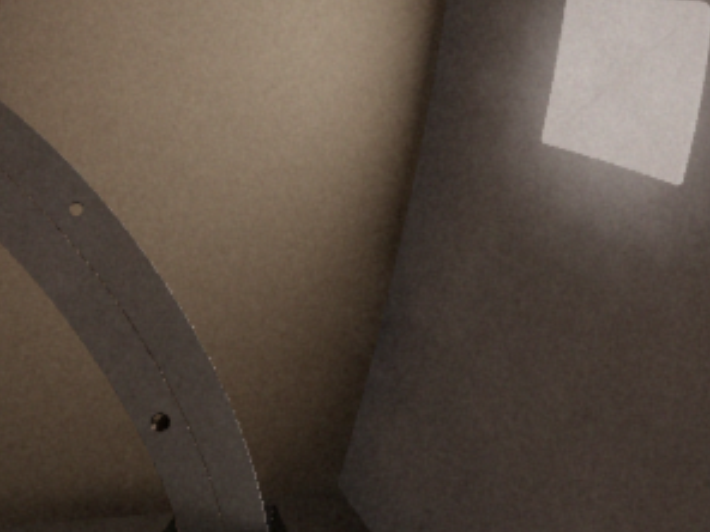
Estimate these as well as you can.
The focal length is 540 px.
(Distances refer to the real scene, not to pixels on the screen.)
**Question:** Give an estimate of the distance between the spot at pixel (209, 449) and the spot at pixel (277, 521). Round it.
**Answer:** 2 inches

**Question:** Who's closer to the camera, the spot at pixel (39, 202) or the spot at pixel (176, 480)?
**Answer:** the spot at pixel (39, 202)

**Question:** the spot at pixel (277, 521) further than 10 inches from cam
(yes/no)
**Answer:** no

**Question:** I'm trying to tell which is farther from the camera, the spot at pixel (233, 497) or the spot at pixel (41, 152).
**Answer:** the spot at pixel (233, 497)

**Question:** For the log: distance between the spot at pixel (125, 387) and the spot at pixel (233, 497)? Round it.
**Answer:** 2 inches

**Question:** From this vantage point, how far off is the spot at pixel (125, 387)? Round it.
**Answer:** 5 inches

